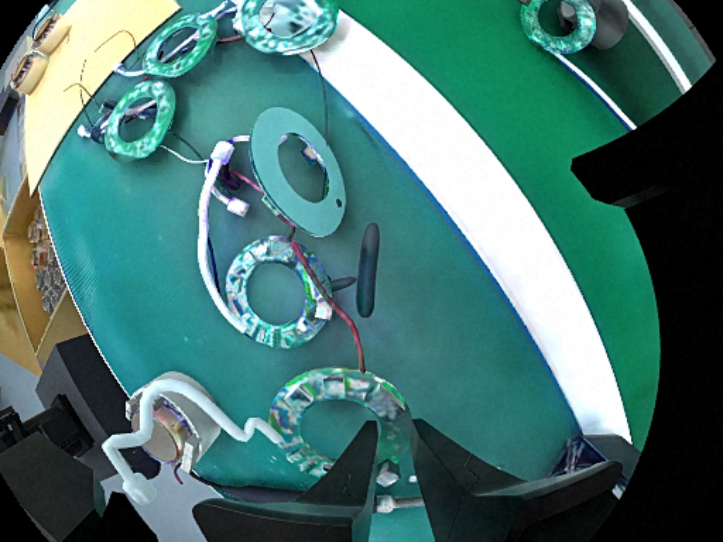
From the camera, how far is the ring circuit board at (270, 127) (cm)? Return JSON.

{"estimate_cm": 9.6}

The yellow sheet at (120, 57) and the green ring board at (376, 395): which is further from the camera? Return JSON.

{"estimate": "yellow sheet"}

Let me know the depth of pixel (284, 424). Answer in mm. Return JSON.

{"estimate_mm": 101}

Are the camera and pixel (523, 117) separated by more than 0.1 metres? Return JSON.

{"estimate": true}

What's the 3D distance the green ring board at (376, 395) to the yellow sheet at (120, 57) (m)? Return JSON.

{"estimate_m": 0.309}

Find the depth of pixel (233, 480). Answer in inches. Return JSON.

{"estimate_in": 6.1}

